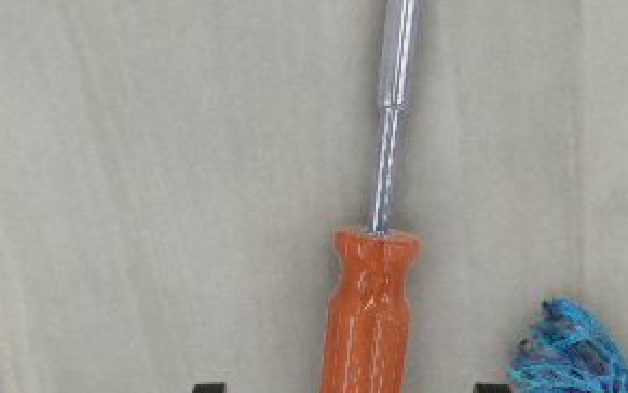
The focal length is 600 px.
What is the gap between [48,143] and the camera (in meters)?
0.217

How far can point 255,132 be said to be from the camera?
214 millimetres

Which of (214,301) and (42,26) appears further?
(214,301)

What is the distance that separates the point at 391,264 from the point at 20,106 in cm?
14.0

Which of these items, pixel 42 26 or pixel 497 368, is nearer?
pixel 42 26

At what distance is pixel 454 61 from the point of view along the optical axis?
20.7cm

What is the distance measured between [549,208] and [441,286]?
0.158ft

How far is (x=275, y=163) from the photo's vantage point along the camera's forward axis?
0.216 metres

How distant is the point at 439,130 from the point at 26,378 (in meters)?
0.189

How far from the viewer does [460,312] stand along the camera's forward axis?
0.744 ft

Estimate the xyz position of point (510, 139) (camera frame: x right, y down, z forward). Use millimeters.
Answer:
(69, -20, 212)

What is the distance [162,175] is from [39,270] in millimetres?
62

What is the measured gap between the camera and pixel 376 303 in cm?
19.7

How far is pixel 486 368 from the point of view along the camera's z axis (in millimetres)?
232

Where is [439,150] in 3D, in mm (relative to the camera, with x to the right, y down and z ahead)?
(44, -16, 214)

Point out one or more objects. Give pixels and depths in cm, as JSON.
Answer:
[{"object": "blue rope", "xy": [609, 389], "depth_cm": 21.2}]

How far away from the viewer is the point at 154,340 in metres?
0.233
